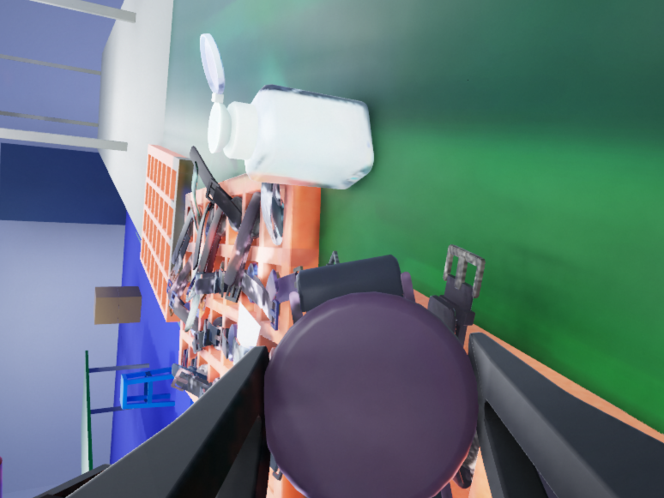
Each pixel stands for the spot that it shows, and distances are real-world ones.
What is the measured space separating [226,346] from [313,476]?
0.461m

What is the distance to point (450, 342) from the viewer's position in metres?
0.105

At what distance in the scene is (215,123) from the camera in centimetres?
37.6

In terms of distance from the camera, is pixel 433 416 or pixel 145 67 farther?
pixel 145 67

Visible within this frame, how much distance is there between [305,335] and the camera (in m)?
0.106

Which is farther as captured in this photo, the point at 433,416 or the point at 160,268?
the point at 160,268

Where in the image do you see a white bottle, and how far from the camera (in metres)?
[286, 127], 0.356 metres

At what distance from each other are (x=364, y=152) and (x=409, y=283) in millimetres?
284

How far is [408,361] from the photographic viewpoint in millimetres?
105

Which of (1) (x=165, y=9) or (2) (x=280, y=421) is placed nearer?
(2) (x=280, y=421)

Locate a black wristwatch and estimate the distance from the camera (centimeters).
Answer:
(461, 297), 23.7 centimeters

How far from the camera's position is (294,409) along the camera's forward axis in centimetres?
10.4

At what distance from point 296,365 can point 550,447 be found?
2.06 inches

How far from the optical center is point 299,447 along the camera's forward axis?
0.341ft

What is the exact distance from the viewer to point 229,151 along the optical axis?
364 mm

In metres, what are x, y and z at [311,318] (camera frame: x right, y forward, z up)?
(-0.004, 0.107, -0.014)

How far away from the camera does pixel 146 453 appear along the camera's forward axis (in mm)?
70

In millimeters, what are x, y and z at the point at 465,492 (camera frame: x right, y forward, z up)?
(70, 268, -128)

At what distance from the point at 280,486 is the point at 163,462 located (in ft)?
1.453
